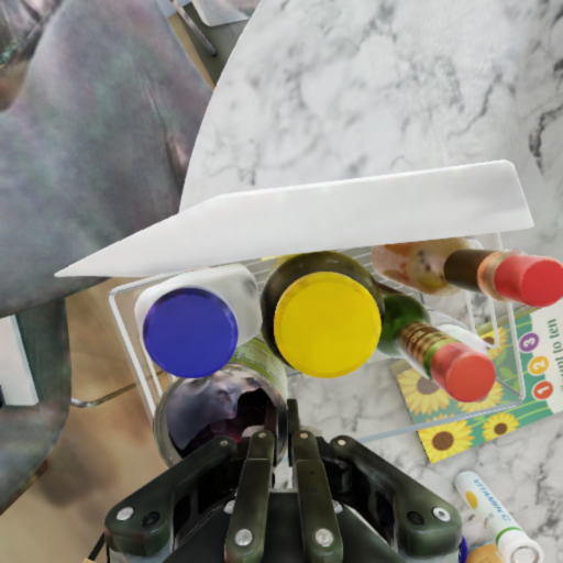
<question>how far behind the white paper bag at x=493, y=196, depth-wise, is pixel x=548, y=131?</question>
<answer>22.1 centimeters.</answer>
<question>checking depth order, pixel x=224, y=40 or pixel x=326, y=338 nearer the camera?</question>
<answer>Pixel x=326, y=338.</answer>
<question>In this picture, how far from the camera is pixel x=22, y=326?</question>
<answer>63.5 centimeters.</answer>
